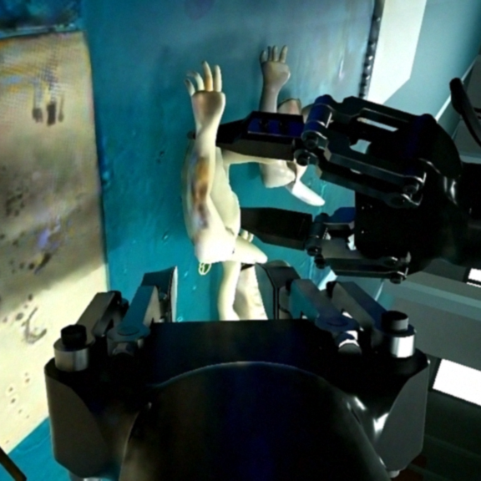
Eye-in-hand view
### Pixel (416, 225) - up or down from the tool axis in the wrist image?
Move up in the image.

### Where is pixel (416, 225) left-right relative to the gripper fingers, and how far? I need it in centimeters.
Around 9.6 cm right.

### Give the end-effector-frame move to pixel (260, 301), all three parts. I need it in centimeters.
4.3 cm right, 7.1 cm down and 14.9 cm forward.

